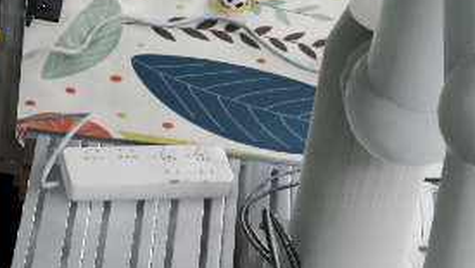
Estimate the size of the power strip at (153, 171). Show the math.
True span ≈ 20.7 cm
Endpoints: (62, 174), (231, 170)
Apparent span = sqrt((231 - 62)^2 + (174 - 170)^2) = 169 px
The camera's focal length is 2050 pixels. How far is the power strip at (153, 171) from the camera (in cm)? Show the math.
Distance from the camera = focal length * true span / apparent span = 2050 * 20.7 / 169 = 251.1 cm
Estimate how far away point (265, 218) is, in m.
2.241
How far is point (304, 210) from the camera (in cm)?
224.1
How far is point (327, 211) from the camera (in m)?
2.211
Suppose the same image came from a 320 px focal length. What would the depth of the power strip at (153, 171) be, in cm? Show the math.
Distance from the camera = focal length * true span / apparent span = 320 * 20.7 / 169 = 39.2 cm
